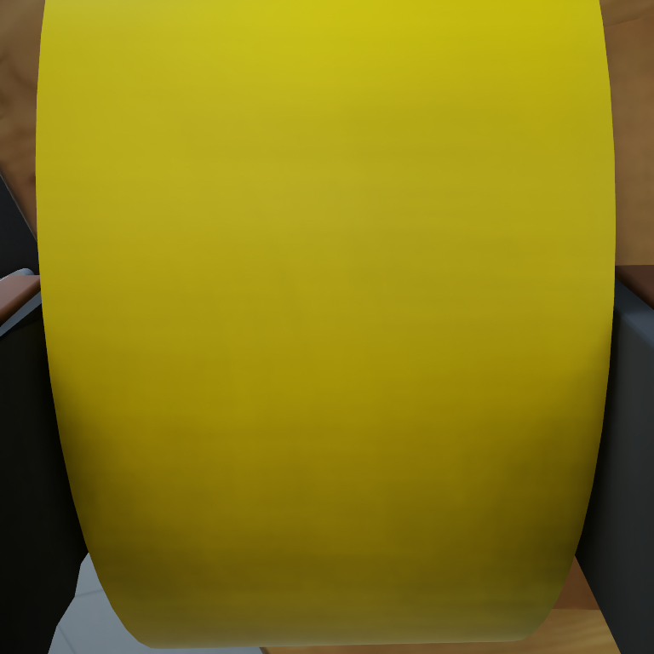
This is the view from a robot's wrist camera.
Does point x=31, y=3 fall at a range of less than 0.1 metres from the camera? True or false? False.
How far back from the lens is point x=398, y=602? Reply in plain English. 0.065 metres, roughly.
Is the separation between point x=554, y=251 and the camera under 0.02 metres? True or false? False.
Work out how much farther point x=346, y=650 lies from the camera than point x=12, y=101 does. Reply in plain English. 0.065 metres.
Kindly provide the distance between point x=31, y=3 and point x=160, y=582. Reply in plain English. roughly 0.309 metres
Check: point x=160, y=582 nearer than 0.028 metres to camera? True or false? False.
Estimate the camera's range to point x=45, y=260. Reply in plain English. Roughly 0.050 metres.
